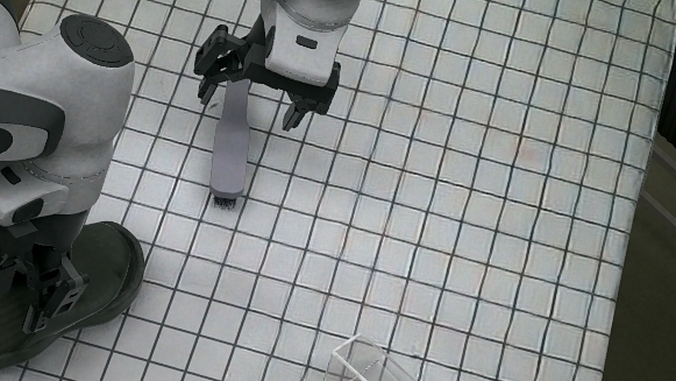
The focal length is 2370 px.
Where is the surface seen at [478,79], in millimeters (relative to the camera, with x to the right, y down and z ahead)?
(160, -125, 2688)

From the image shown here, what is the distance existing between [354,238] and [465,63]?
293 millimetres

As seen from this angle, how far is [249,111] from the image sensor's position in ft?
8.584

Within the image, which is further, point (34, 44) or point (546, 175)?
point (546, 175)

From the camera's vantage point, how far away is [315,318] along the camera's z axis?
2.453 metres

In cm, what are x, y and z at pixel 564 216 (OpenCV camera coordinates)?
(24.7, 2.8, 258.0)

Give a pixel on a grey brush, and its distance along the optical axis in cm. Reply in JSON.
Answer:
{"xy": [225, 175], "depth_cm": 250.4}

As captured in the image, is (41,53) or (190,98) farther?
(190,98)

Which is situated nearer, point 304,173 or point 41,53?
point 41,53

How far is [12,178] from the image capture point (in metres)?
2.124

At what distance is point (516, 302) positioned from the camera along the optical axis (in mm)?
2499

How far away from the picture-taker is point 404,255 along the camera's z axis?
251.9cm

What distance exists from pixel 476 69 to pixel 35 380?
0.655 meters

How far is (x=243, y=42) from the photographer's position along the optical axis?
2.417 meters

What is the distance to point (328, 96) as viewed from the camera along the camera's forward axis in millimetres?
2351

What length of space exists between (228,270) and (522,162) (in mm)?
367

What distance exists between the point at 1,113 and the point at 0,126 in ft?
0.040

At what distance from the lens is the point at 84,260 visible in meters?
2.392
